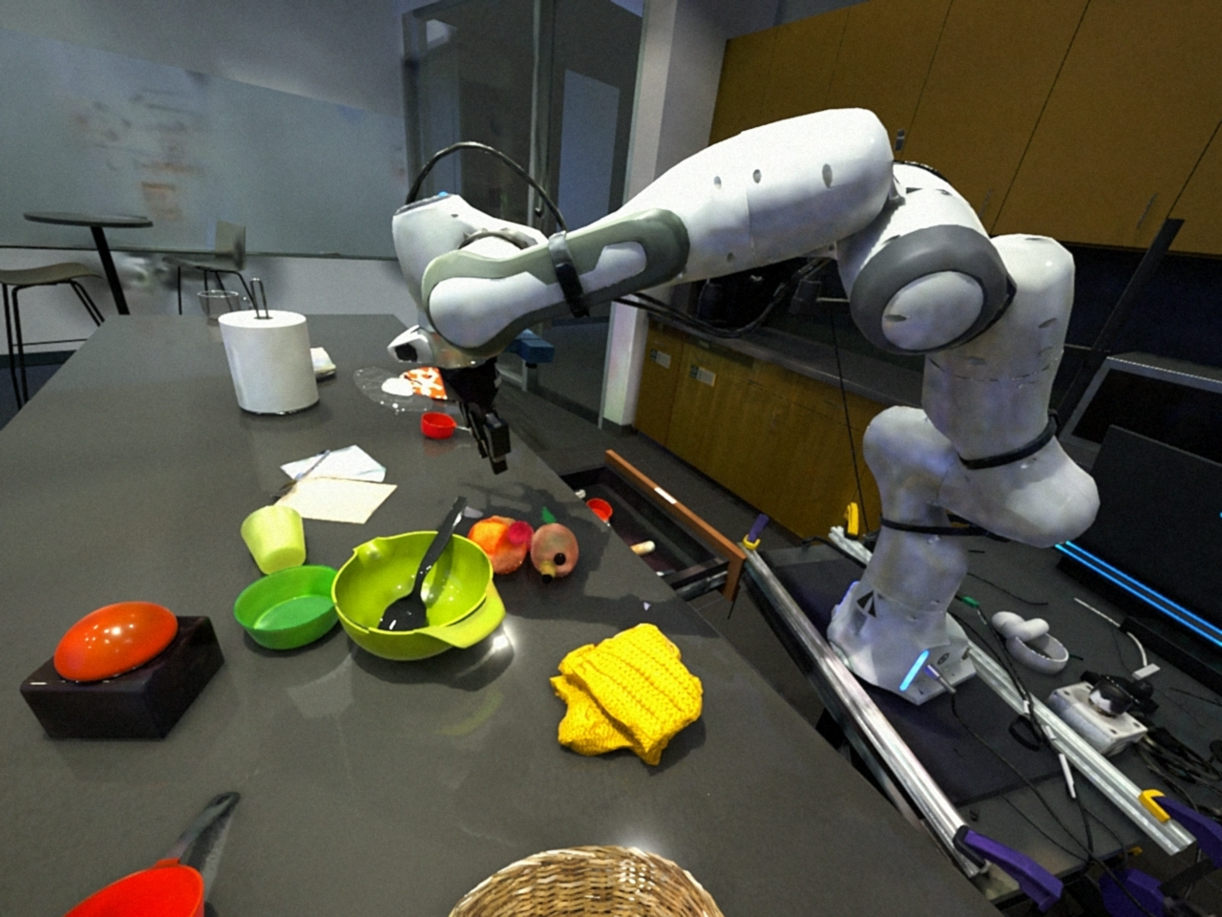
**Question:** Width across the yellow cloth, please. Use a full sentence.
**Answer:** The real-world width of the yellow cloth is close to 163 mm.

**Question:** Please estimate the real-world length of the paper towel roll near <282, 363>, taking its longest visible dimension. Use a full sentence.
**Answer:** The object referred to as the paper towel roll near <282, 363> is roughly 252 mm long.

**Question:** depth of the black spoon near <399, 616>
Use a full sentence.
**Answer:** Along the camera's viewing axis, the black spoon near <399, 616> is 640 mm out.

**Question:** Which is nearer in depth, the yellow cloth or the paper towel roll near <282, 363>? Use a full sentence.
**Answer:** Weighing the yellow cloth against the paper towel roll near <282, 363> for camera distance, the nearer is the yellow cloth.

